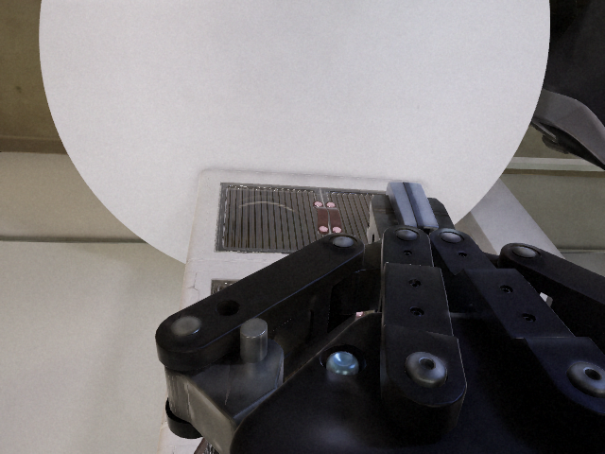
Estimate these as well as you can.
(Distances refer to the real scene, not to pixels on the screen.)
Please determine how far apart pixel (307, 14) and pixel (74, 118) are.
Around 45.5 cm
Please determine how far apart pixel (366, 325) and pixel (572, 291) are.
Around 5.0 cm
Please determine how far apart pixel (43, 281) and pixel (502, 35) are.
Around 109.6 cm
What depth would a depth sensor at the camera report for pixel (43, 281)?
Around 106.5 cm
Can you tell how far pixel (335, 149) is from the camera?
Around 91.5 cm
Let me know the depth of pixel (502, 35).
Around 80.6 cm
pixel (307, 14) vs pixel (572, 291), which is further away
Pixel (307, 14)
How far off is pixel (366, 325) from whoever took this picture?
Around 9.2 cm
